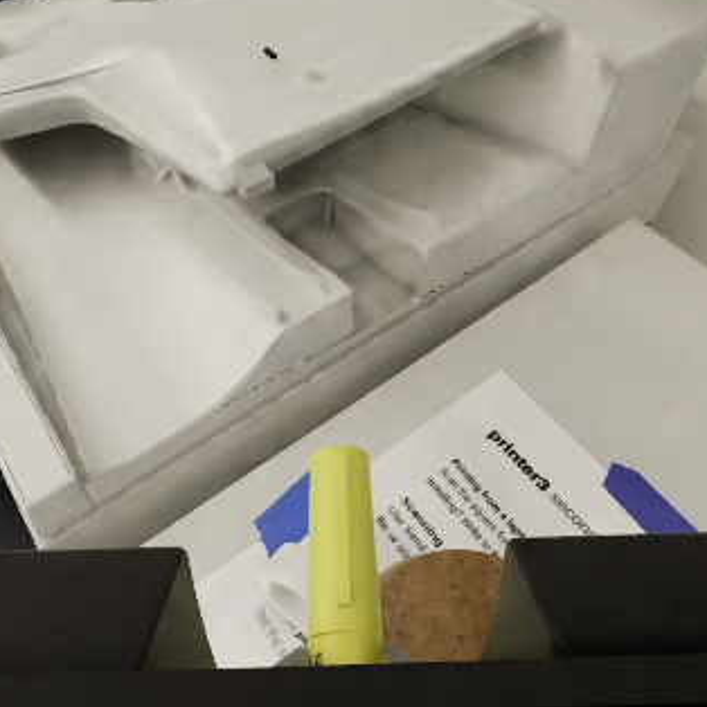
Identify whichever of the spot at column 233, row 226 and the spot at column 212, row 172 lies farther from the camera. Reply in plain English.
It's the spot at column 233, row 226.
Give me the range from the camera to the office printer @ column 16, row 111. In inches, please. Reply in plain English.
13.8in from the camera.
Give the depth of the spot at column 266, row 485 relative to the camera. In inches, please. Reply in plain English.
That's 13.8in.
